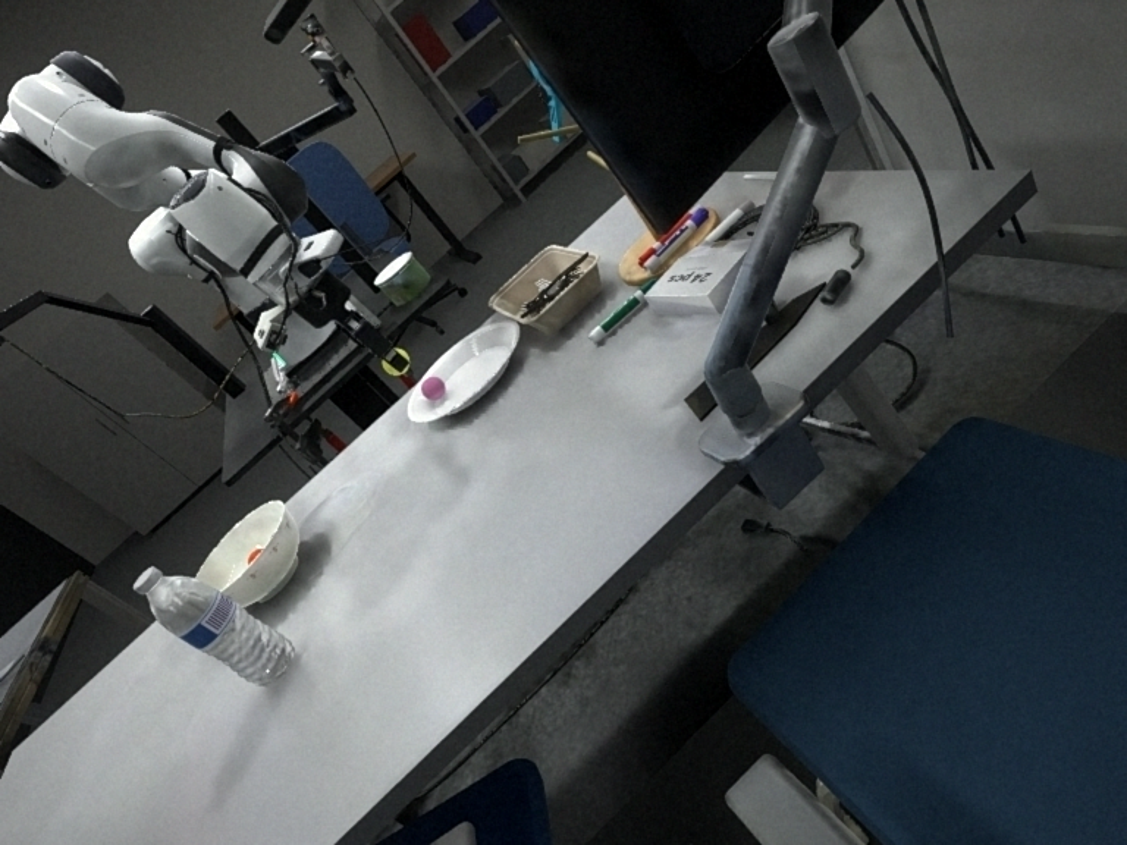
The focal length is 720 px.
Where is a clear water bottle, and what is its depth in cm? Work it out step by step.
Location: (247, 637)
Edges: (155, 585), (286, 672)
Apparent span = sqrt((286 - 155)^2 + (672 - 585)^2) = 157 px
True span ≈ 18.0 cm
Depth = focal length * true span / apparent span = 720 * 18.0 / 157 = 82.5 cm
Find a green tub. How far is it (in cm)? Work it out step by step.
Location: (407, 282)
Edges: (389, 299), (423, 268)
Apparent span = sqrt((423 - 389)^2 + (299 - 268)^2) = 46 px
True span ≈ 9.9 cm
Depth = focal length * true span / apparent span = 720 * 9.9 / 46 = 155.0 cm
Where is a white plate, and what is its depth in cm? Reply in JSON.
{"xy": [467, 379], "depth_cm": 117.3}
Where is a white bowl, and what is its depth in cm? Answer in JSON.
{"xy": [263, 584], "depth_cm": 99.1}
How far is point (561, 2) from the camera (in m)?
0.60
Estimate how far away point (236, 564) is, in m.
1.11
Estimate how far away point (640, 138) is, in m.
0.66
